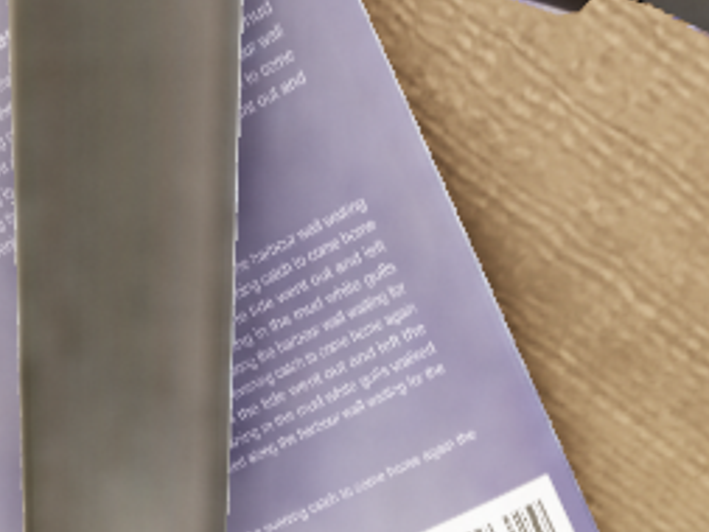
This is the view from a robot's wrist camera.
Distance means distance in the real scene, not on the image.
| distance from the point at column 531, row 396 to the point at column 273, row 278 | 72 mm. |
| greater camera distance (the point at column 107, row 312, the point at column 393, row 225) | The point at column 393, row 225. |
| depth of the point at column 82, row 135 | 147 mm. |
| the point at column 141, row 407 → the point at column 189, row 511 length | 25 mm. |
| range to the point at column 141, row 407 | 152 mm. |
| Distance (the point at column 393, row 225, the point at column 107, row 312) | 73 mm. |
